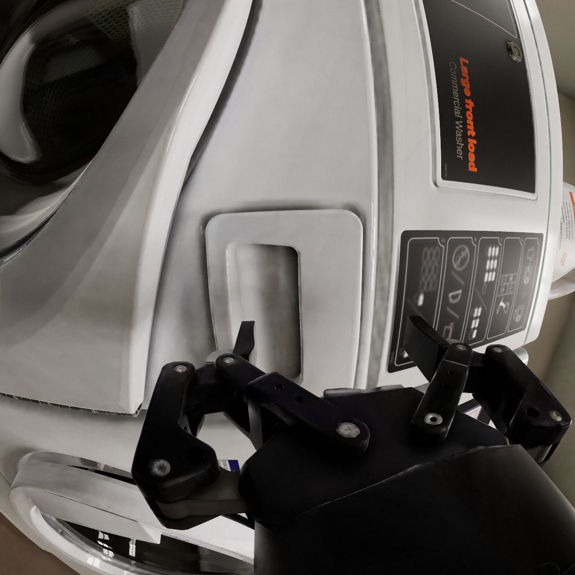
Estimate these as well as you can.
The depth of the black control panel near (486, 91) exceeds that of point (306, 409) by 83 mm.
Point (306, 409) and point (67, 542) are 673 mm apart.
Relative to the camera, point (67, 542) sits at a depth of 307 mm.
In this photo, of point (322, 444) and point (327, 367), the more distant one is point (327, 367).
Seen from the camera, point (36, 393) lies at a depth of 173 mm.
